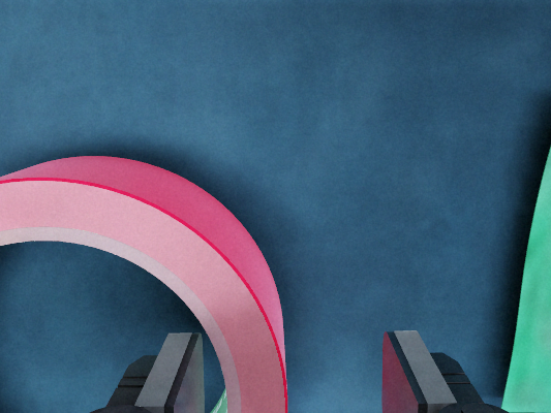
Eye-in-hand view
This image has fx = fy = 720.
### The surface at [231, 398] vs the surface at [1, 342]: is the first one nearer the camera?
yes

### is the camera less than 27 cm away from the surface at [207, 156]
yes

### How far back from the lens is the surface at [473, 63]?
18.7 cm

### Say the depth of the surface at [96, 39].
18.6 cm

### distance camera the surface at [227, 344]
15.2 cm

### How far is the surface at [345, 376] from where the picture was taken?
20.3 cm

### Distance, the surface at [227, 344] to the surface at [207, 156]?
5.9 cm

